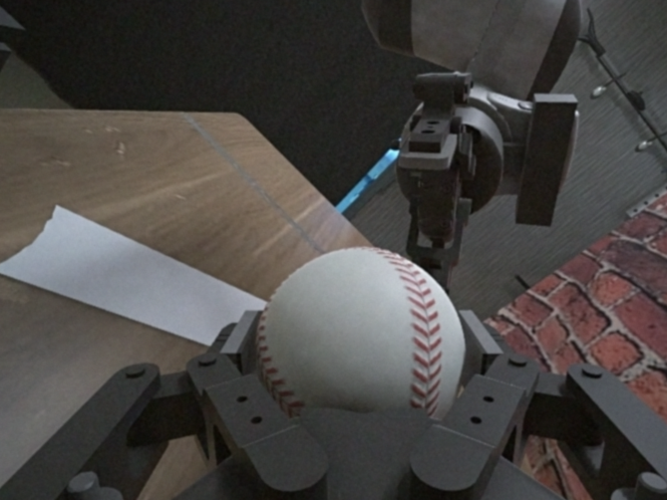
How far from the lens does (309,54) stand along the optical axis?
1801 millimetres

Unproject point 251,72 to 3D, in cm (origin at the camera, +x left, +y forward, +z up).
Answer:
(35.2, 185.9, 77.1)

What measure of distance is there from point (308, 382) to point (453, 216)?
16.8 cm

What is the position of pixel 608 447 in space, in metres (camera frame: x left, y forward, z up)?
(-0.064, 0.096, -0.046)

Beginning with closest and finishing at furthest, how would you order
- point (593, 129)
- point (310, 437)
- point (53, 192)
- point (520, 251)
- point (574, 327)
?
point (310, 437)
point (53, 192)
point (574, 327)
point (593, 129)
point (520, 251)

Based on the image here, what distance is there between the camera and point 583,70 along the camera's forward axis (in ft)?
5.502

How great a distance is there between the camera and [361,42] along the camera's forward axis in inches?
68.22

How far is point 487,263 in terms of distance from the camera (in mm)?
1979

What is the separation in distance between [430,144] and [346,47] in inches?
68.72

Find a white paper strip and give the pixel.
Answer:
[193,296]

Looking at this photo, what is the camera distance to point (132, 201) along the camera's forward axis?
37.9 centimetres

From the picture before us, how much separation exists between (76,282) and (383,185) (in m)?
1.746

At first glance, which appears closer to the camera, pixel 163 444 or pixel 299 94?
pixel 163 444

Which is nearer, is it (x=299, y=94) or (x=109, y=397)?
(x=109, y=397)

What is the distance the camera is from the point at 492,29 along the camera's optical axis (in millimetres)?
327

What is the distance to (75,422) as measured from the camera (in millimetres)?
99

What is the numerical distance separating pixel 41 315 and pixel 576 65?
6.538ft

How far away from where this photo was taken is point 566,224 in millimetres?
1863
